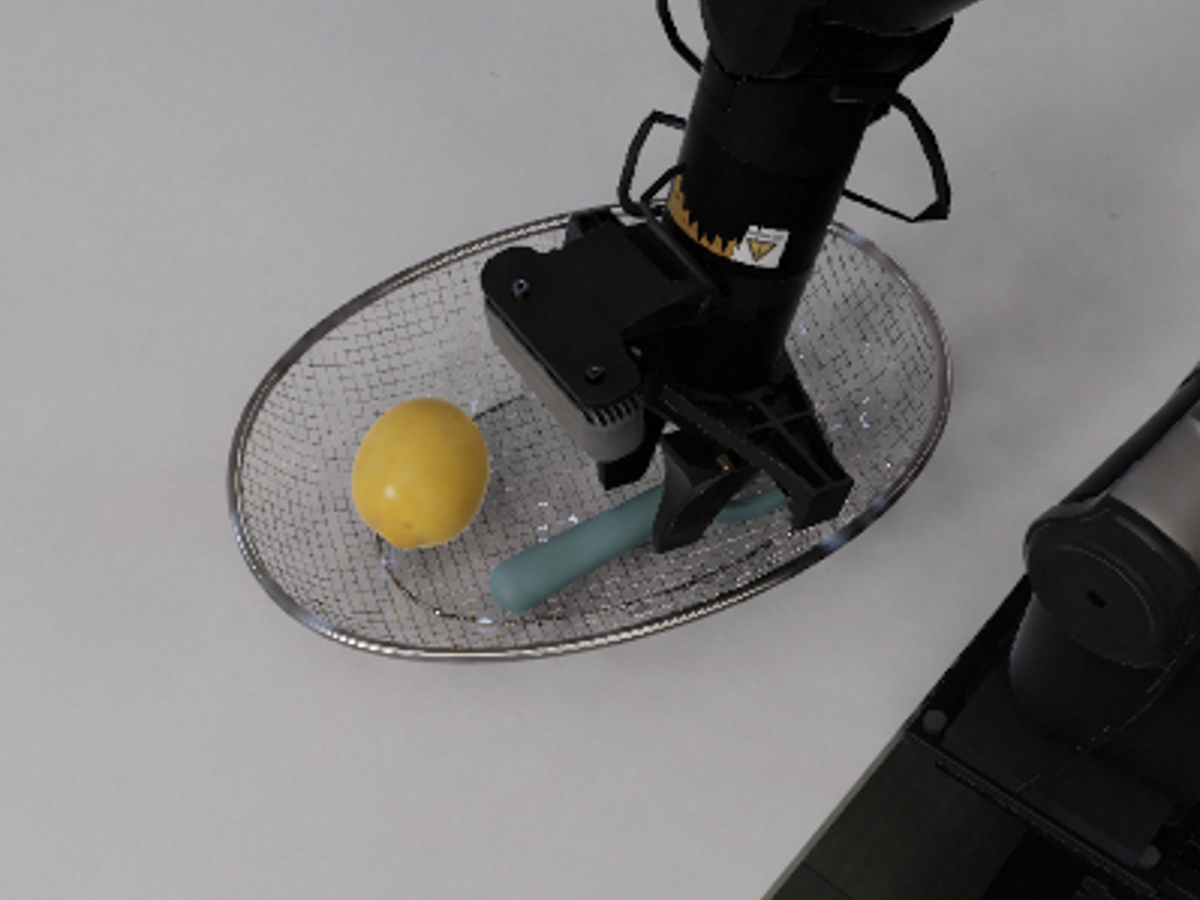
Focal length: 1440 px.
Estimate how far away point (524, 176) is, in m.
0.761
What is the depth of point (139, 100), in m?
0.809
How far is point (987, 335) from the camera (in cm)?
69.1
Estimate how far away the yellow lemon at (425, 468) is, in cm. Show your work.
True size ≈ 6.3 cm
Edges: (378, 532), (466, 414)
Apparent size = √((466 - 378)² + (532 - 414)²) = 147 px
Depth = focal length · true size / apparent size = 1440 · 6.3 / 147 = 61.7 cm
